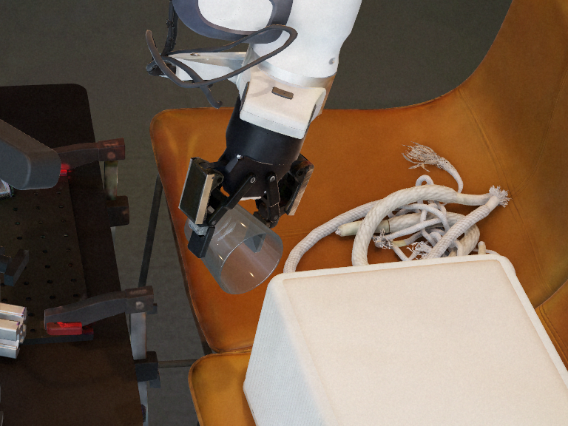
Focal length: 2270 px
How far away from the viewer does the long white cord at [435, 208] sit?
Answer: 2.72 m
Seen from the camera, which is farther off, the short white cord at [408, 241] or the spot at [429, 396]?
Answer: the short white cord at [408, 241]
I want to know how far the thick white rope at [373, 222] is from the camera.
Answer: 2.70 m
